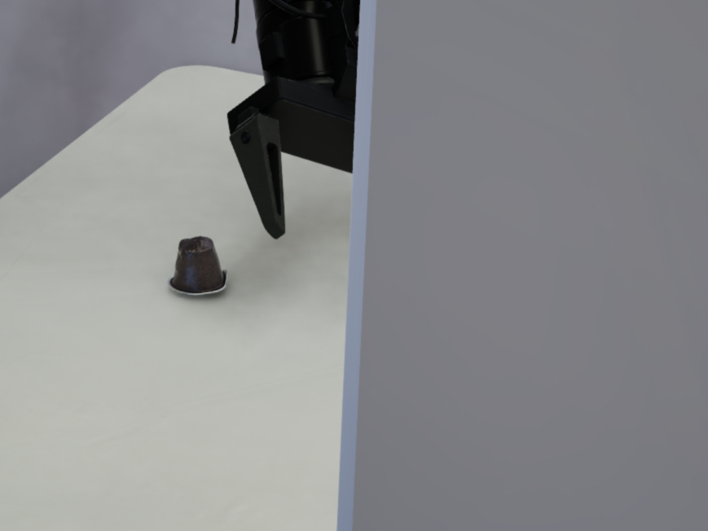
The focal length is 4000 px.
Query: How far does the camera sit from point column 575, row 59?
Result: About 4.0 ft.
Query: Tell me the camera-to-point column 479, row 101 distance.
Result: About 4.2 ft.
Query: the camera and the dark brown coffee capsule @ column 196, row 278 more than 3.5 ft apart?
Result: Yes.
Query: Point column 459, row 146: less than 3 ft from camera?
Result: No.
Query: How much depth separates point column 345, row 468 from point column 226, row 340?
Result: About 3.2 ft.
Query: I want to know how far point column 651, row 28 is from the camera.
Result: About 3.9 ft.
